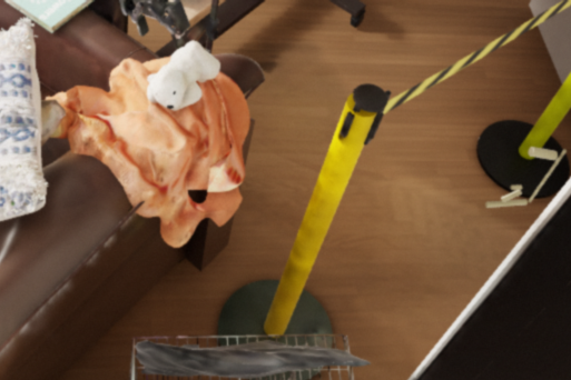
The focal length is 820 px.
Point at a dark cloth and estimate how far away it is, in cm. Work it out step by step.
Location: (272, 360)
Endpoints: (138, 359), (362, 359)
Size in the image = 362 − 138 = 224 px
Physical size ≈ 43.9 cm
Distance from the camera = focal length × physical size / size in the image = 820 × 43.9 / 224 = 160.7 cm
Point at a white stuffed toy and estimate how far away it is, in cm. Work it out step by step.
Location: (176, 92)
Endpoints: (168, 63), (200, 98)
Size in the image = √((200 − 168)² + (98 − 63)²) = 47 px
Physical size ≈ 9.4 cm
Distance from the camera = focal length × physical size / size in the image = 820 × 9.4 / 47 = 164.0 cm
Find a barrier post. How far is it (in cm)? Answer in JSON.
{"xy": [257, 299], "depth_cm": 241.2}
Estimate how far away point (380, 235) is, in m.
2.65
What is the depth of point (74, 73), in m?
2.11
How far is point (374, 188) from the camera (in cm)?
275.7
